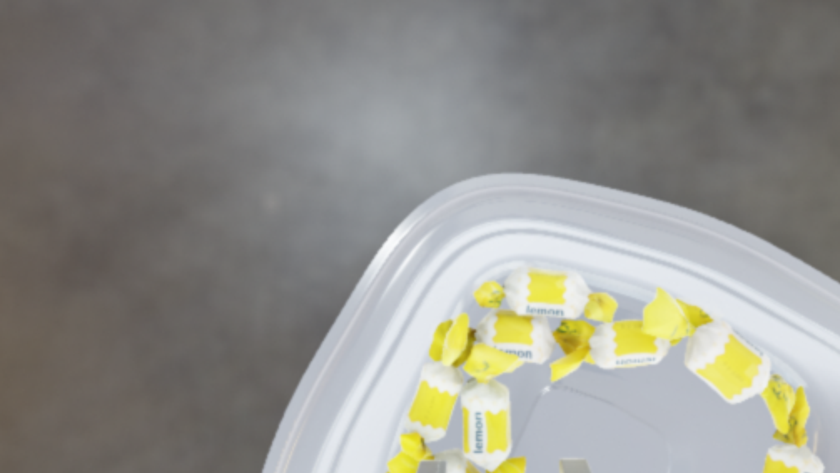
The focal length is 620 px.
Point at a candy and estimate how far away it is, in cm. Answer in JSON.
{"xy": [525, 279], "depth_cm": 19.8}
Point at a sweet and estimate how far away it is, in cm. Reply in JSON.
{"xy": [490, 443], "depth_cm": 19.6}
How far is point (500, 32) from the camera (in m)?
0.218
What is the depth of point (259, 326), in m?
0.219
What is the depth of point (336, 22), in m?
0.223
